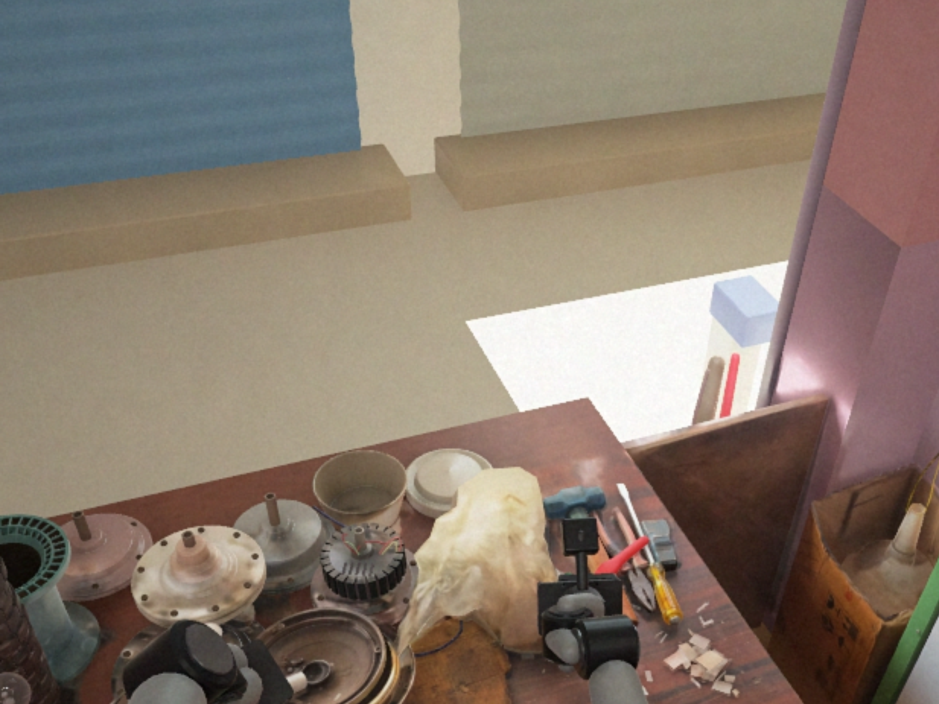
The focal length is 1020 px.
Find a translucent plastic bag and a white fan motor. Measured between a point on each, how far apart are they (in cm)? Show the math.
Translucent plastic bag: at (480, 537), depth ≈ 140.9 cm
White fan motor: at (177, 570), depth ≈ 133.7 cm
Offset in the image plane ≈ 39.0 cm
Depth offset = 140.9 − 133.7 = 7.2 cm
Straight-line distance = √(offset in the image plane² + depth offset²) = √(39.0² + 7.2²) = 39.7 cm
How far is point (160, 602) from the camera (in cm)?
133.3
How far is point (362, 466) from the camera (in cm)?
162.7
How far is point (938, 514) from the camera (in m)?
2.063
